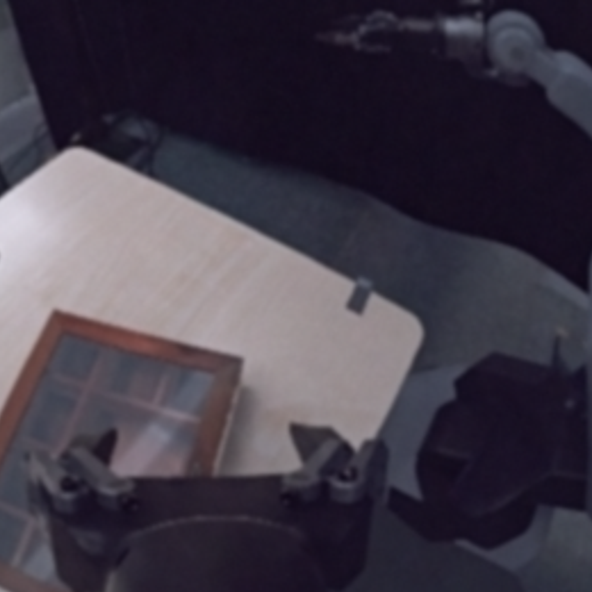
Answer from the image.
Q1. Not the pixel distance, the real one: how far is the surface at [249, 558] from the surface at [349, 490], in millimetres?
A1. Around 49 mm.

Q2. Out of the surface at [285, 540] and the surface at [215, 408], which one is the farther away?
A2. The surface at [215, 408].

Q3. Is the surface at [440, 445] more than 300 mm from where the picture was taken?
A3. Yes.

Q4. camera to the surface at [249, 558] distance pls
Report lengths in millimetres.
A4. Around 67 mm.

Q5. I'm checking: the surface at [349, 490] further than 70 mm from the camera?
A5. Yes.

